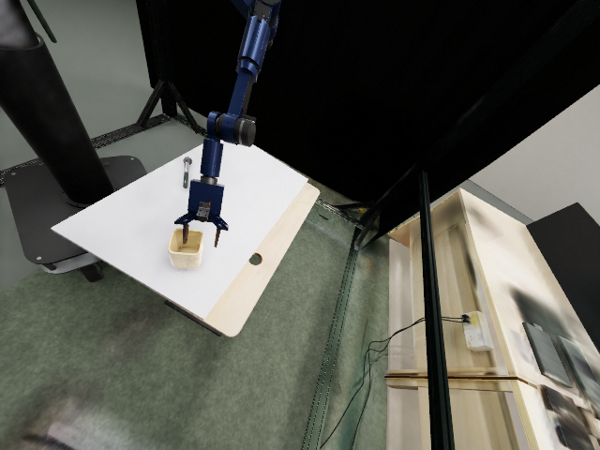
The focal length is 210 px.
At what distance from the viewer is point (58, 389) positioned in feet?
2.770

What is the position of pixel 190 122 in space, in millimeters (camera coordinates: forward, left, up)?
(1912, 1017, 956)

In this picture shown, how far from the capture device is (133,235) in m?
0.637

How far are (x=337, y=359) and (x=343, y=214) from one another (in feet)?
4.123

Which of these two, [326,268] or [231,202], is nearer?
[231,202]

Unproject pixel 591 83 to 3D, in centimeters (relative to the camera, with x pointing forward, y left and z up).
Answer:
(82.5, -117.0, 56.7)

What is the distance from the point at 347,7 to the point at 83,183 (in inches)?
67.57

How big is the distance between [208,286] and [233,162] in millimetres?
594

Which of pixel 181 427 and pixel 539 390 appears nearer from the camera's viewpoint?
pixel 539 390

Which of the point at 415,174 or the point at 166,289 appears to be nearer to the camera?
the point at 166,289

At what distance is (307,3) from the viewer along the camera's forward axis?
1.330 metres

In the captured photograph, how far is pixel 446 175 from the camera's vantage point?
5.160 feet

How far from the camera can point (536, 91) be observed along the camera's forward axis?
1.149 metres

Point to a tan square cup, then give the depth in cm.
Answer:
(191, 258), 57.7 cm

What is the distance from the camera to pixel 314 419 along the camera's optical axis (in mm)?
1081

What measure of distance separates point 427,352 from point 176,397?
1.109 metres

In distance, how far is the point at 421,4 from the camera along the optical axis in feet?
3.804

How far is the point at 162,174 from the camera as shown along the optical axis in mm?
796
